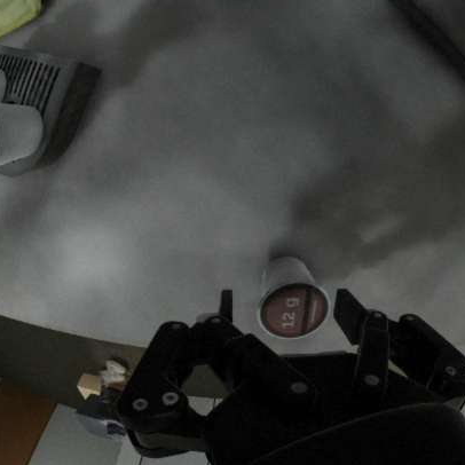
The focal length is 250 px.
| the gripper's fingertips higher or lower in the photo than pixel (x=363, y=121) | lower |
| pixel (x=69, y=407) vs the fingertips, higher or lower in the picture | lower |
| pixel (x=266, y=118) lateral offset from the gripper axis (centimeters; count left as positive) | 1.4 |
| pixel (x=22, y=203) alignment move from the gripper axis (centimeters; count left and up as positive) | (22.9, 7.5) |
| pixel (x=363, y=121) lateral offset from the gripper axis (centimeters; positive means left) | -5.4 |
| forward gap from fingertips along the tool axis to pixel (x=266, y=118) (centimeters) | 1.1 |
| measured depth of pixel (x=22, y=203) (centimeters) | 17.4 |
